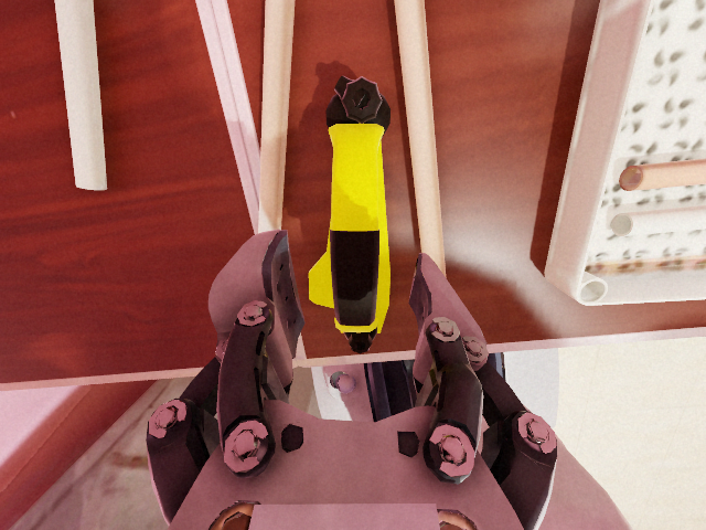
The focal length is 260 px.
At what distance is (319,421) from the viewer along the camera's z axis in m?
0.06

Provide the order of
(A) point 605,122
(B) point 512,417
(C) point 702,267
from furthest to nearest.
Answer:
(C) point 702,267 > (A) point 605,122 > (B) point 512,417

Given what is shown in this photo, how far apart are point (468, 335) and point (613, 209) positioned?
0.579 ft

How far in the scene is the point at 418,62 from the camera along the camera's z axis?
0.14 m

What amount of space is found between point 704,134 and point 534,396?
0.63m

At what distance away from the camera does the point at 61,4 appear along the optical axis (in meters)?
0.14

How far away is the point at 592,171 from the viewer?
15.3 cm

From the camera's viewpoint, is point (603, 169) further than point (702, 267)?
No

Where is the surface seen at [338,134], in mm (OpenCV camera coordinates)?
(-7, -66, 133)

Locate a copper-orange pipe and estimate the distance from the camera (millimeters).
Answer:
[690,172], 156 millimeters

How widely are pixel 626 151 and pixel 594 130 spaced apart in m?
0.04

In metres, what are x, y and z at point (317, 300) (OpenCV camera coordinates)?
(-0.028, 0.028, 0.203)

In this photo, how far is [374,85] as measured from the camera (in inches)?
5.21

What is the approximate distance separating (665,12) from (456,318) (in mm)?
211

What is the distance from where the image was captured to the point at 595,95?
0.15 meters

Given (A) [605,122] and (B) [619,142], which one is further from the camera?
(B) [619,142]

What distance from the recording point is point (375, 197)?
0.415 ft

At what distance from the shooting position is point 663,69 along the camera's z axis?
152 mm
